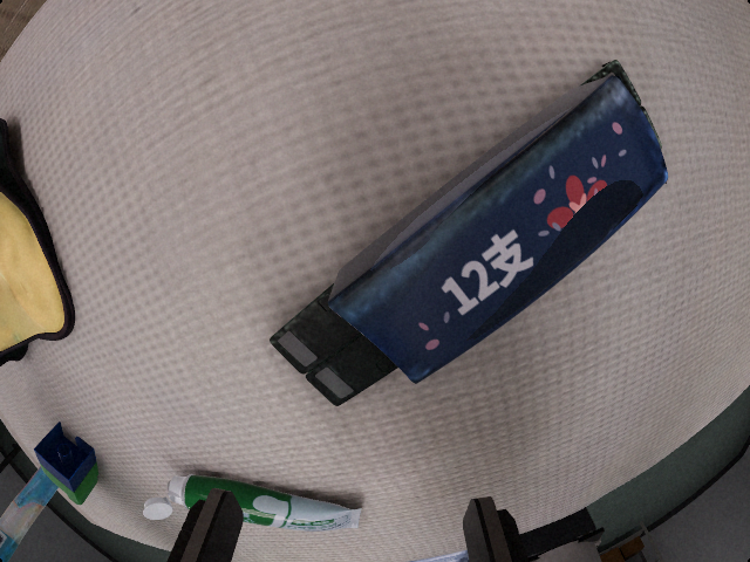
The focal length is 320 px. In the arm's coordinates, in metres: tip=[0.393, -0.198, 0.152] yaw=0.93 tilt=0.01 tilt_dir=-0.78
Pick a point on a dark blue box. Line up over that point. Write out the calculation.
Dark blue box: at (533, 197)
Spot straight below the gripper: (359, 370)
Gap right in the picture ≈ 0.069 m
Gap up in the picture ≈ 0.104 m
Picture right, in the arm's axes = (cos(yaw), sin(yaw)) = (cos(0.93), sin(0.93)) = (0.598, 0.802)
Picture up, in the arm's axes = (-sin(yaw), cos(yaw)) = (-0.802, 0.598)
Move = gap right × picture right + gap up × picture up = 0.069 × (0.598, 0.802) + 0.104 × (-0.802, 0.598) = (-0.042, 0.118) m
Target = tip + move = (0.393, -0.198) + (-0.042, 0.118) = (0.351, -0.080) m
Length of the move = √((-0.042)² + 0.118²) = 0.125 m
Lined up already (within 0.02 m)? 0.125 ≥ 0.02, so no
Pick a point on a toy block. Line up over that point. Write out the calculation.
Toy block: at (76, 460)
Spot straight below the gripper: (359, 370)
Gap right in the picture ≈ -0.381 m
Gap up in the picture ≈ -0.194 m
Picture right, in the arm's axes = (cos(yaw), sin(yaw)) = (cos(0.93), sin(0.93)) = (0.598, 0.802)
Picture up, in the arm's axes = (-sin(yaw), cos(yaw)) = (-0.802, 0.598)
Move = gap right × picture right + gap up × picture up = -0.381 × (0.598, 0.802) + (-0.194) × (-0.802, 0.598) = (-0.072, -0.422) m
Target = tip + move = (0.393, -0.198) + (-0.072, -0.422) = (0.321, -0.620) m
Length of the move = √((-0.072)² + (-0.422)²) = 0.428 m
Lined up already (within 0.02 m)? 0.428 ≥ 0.02, so no
